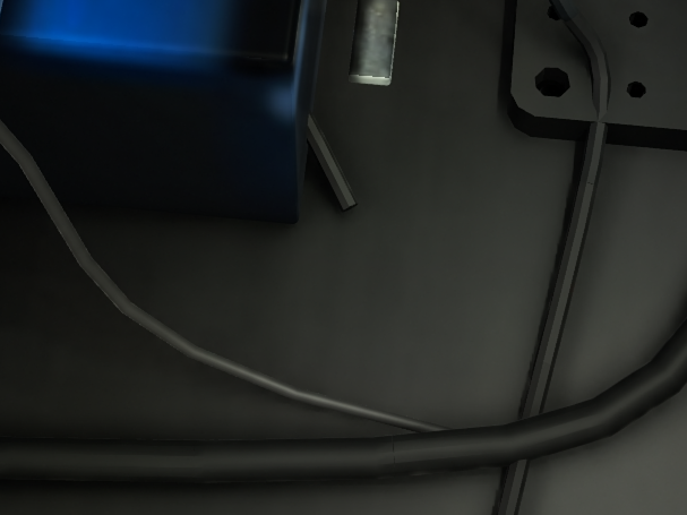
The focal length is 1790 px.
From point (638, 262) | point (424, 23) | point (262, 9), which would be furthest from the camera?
point (424, 23)

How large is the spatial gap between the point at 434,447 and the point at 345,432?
0.094ft

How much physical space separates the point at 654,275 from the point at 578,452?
0.061m

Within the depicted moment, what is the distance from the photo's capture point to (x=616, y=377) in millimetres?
514

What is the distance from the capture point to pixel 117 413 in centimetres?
50.9

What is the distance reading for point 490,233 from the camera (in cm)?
53.4

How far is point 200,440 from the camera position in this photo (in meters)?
0.495

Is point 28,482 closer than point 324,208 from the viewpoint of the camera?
Yes

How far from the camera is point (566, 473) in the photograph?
50.2 cm

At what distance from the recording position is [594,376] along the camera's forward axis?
0.514 meters

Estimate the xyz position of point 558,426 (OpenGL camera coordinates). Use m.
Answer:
(0.060, -0.047, -0.495)

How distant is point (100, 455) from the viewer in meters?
0.490

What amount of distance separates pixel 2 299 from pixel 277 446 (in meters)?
0.096

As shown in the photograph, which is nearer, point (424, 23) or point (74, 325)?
point (74, 325)

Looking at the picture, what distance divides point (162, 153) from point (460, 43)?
0.114 meters

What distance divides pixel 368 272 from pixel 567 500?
0.089 metres

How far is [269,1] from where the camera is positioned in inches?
18.05

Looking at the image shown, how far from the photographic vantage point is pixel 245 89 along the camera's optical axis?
1.528 feet

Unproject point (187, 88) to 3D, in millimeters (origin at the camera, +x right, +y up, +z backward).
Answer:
(-41, 44, -468)

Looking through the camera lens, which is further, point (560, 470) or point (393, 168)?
point (393, 168)

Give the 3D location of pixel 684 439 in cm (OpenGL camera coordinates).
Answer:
(9.6, -5.2, -50.6)

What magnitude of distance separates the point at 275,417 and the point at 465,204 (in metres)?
0.088

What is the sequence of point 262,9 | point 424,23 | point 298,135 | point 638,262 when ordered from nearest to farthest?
1. point 262,9
2. point 298,135
3. point 638,262
4. point 424,23
